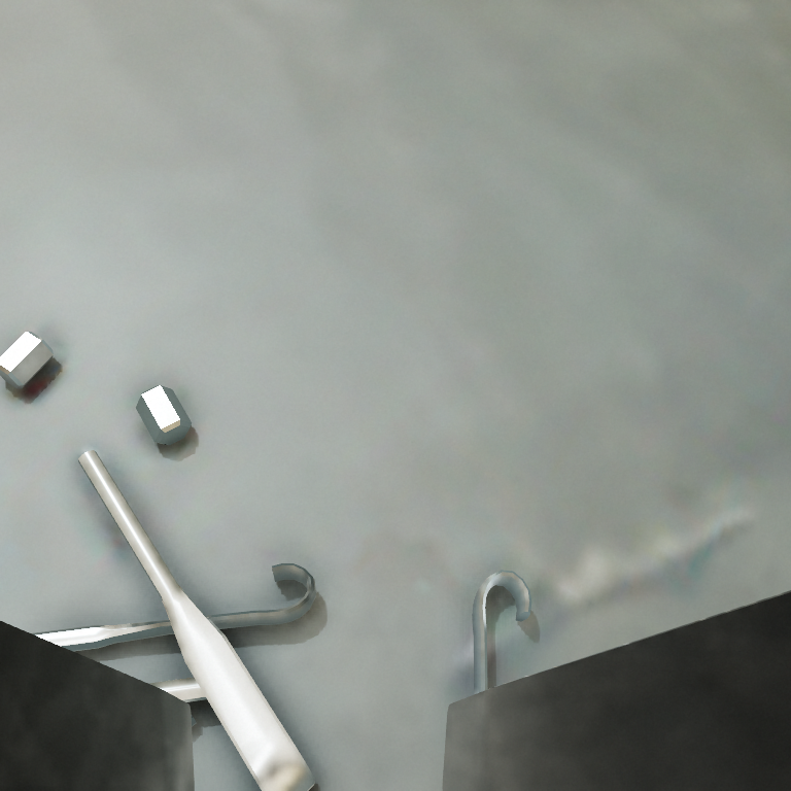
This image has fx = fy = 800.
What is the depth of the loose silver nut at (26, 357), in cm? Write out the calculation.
Real span ≈ 1.6 cm
Opposite edges: (4, 379), (44, 340)
Span in the image = √((44 − 4)² + (379 − 340)²) = 56 px
Depth = focal length × real span ÷ span in the image = 800 × 1.6 ÷ 56 = 22.9 cm
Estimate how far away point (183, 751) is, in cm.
7.6
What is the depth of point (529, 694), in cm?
5.4
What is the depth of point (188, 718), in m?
0.08
